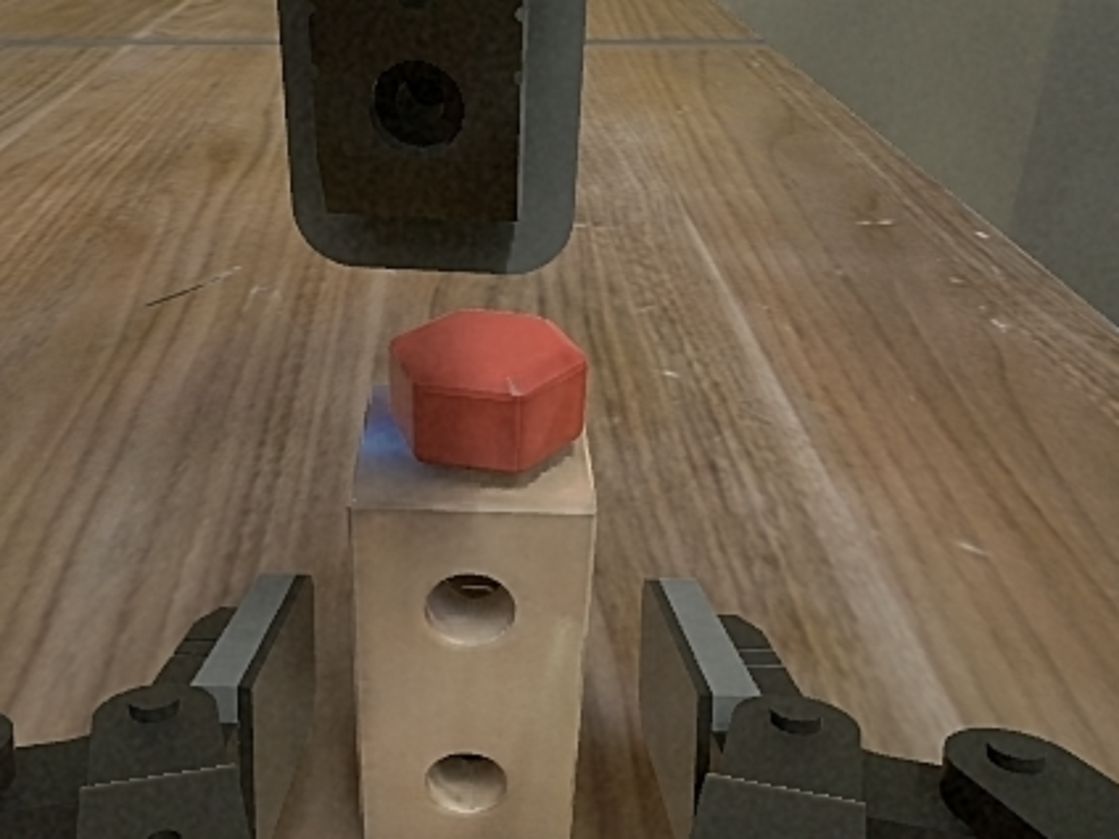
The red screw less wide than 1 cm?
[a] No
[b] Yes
a
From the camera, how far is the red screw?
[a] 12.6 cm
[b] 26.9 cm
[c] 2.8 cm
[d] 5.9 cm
a
